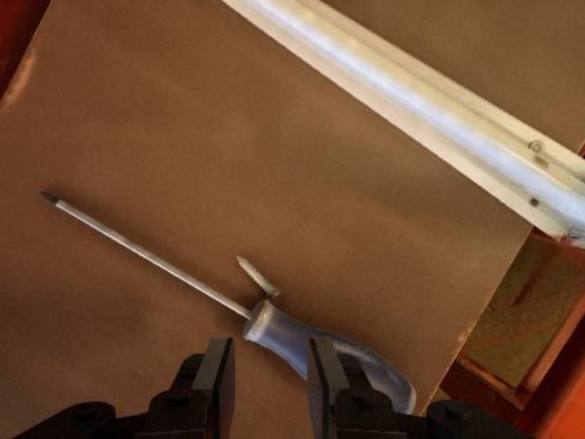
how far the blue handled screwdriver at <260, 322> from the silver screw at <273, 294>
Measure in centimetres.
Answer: Roughly 1.7 cm.
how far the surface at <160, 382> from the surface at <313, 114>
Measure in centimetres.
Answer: Roughly 13.8 cm.
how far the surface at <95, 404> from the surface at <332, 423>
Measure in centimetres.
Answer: Roughly 5.1 cm.
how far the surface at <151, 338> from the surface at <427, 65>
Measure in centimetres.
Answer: Roughly 17.2 cm.
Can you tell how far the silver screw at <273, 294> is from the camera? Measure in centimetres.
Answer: Roughly 21.6 cm.
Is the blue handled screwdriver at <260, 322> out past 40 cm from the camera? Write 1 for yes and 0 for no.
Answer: 0
